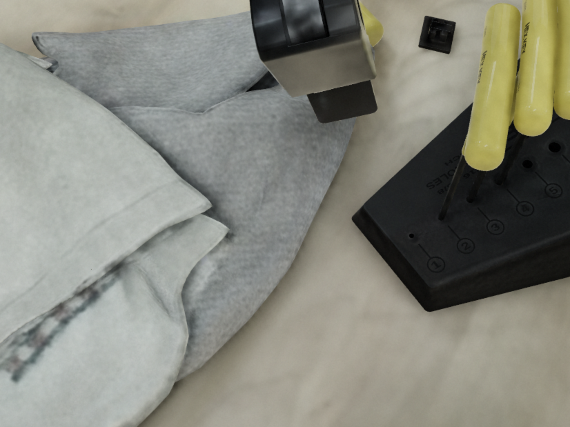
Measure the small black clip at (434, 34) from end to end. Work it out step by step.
Real size ~ 1.7 cm
Edges: (421, 31), (453, 38)
Size in pixels = sqrt((453 - 421)**2 + (38 - 31)**2) = 33 px
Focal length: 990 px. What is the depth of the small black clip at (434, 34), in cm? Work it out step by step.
Distance = focal length * real size / size in pixels = 990 * 1.7 / 33 = 51.0 cm
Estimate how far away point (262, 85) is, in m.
0.497
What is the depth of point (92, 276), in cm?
38.2
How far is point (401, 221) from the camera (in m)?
0.438
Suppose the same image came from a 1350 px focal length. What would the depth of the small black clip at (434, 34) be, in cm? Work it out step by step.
Distance = focal length * real size / size in pixels = 1350 * 1.7 / 33 = 69.5 cm
